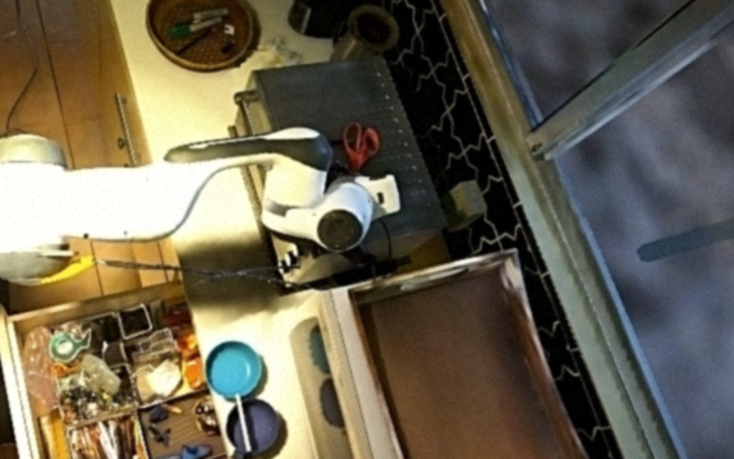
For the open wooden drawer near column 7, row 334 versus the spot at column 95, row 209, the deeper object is the open wooden drawer near column 7, row 334.
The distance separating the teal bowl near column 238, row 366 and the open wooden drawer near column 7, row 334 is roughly 0.46 meters.
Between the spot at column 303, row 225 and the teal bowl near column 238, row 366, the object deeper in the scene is the teal bowl near column 238, row 366.
